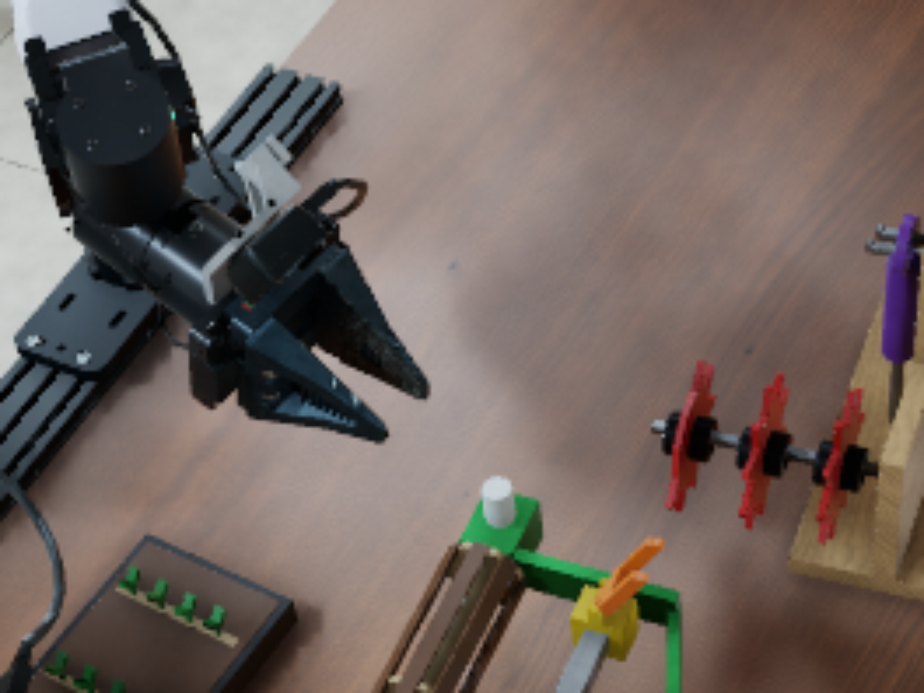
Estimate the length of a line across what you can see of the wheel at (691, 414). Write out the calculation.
Physical size ≈ 8.2 cm
Edge pixels: (678, 510), (699, 360)
Size in pixels = √((699 − 678)² + (510 − 360)²) = 151 px
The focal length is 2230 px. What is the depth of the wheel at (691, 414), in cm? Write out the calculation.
Distance from the camera = focal length × physical size / size in pixels = 2230 × 8.2 / 151 = 121.1 cm
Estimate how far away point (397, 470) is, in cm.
130.5
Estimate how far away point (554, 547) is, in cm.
124.8
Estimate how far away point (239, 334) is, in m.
1.109
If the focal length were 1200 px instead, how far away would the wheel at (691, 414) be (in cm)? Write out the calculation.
Distance from the camera = focal length × physical size / size in pixels = 1200 × 8.2 / 151 = 65.2 cm
